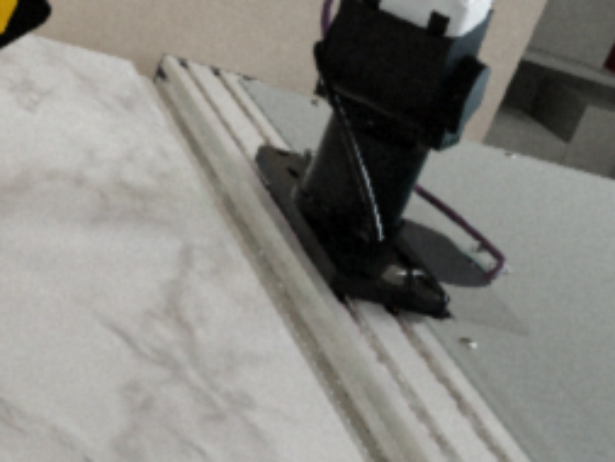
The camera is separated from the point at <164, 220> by 67.4 centimeters.
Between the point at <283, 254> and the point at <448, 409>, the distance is 16.4 centimeters.
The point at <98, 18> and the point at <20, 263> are 47.6 centimeters apart.
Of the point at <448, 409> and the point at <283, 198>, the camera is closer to the point at <448, 409>.
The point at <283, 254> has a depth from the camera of 72.4 centimeters.
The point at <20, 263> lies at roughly 55.8 centimeters from the camera.
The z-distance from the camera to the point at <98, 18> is 99.4 centimeters.
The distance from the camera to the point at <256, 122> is 94.2 centimeters.
